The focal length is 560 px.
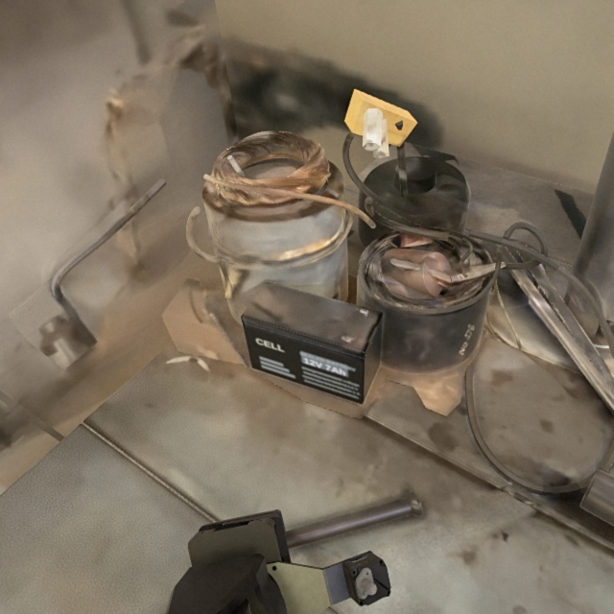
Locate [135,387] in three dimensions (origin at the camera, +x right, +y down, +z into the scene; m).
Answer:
(-0.213, 0.100, 0.704)

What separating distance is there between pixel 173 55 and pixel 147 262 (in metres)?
0.494

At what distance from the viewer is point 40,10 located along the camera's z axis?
0.990m

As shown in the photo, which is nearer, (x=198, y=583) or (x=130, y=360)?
(x=198, y=583)

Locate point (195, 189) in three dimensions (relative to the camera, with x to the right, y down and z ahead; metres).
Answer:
(-0.292, -0.308, 1.478)

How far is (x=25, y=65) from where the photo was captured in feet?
3.298

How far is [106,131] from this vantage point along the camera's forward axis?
1.194 metres

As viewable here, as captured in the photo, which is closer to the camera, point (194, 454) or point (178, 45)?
point (194, 454)

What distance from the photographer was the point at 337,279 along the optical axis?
2.363ft

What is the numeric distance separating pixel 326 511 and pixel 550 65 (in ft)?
2.697

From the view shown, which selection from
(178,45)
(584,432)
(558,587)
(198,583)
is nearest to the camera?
(198,583)

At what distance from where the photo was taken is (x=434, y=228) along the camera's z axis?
2.321 feet

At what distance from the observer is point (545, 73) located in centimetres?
96.6

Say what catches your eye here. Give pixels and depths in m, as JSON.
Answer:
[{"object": "black battery", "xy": [298, 342], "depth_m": 0.624}, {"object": "cardboard scrap", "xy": [190, 324], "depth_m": 0.770}, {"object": "copper scrap", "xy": [434, 268], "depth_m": 0.642}, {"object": "metal strip", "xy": [603, 374], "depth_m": 0.646}, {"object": "grey cable", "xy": [531, 252], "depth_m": 0.613}, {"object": "dark scraper", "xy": [312, 531], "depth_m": 0.543}]

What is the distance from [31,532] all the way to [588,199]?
2.956ft

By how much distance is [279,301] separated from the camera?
0.650 m

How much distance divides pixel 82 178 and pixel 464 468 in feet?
3.201

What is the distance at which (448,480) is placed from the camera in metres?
0.588
